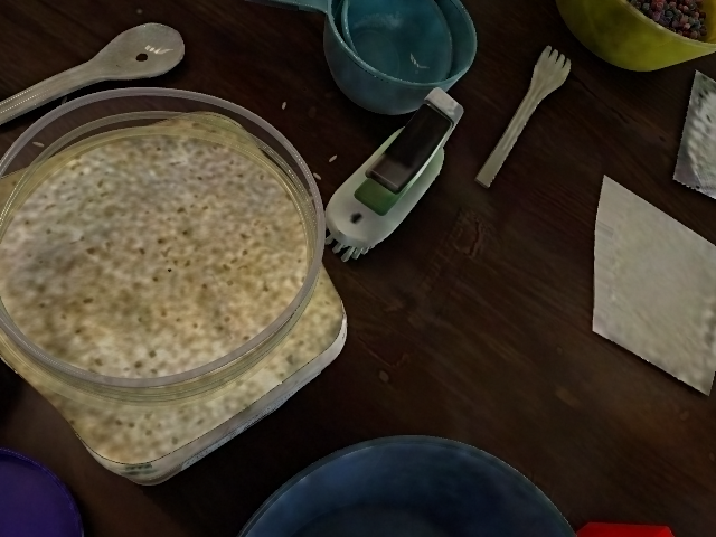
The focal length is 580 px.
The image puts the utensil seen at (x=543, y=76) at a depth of 42.1 cm.
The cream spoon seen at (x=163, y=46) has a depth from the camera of 34.5 cm.
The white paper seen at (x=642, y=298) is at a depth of 38.9 cm.
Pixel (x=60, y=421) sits 26.3 cm from the camera.
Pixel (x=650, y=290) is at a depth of 39.4 cm.
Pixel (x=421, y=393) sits 32.0 cm from the camera.
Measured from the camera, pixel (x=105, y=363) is 16.8 cm away.
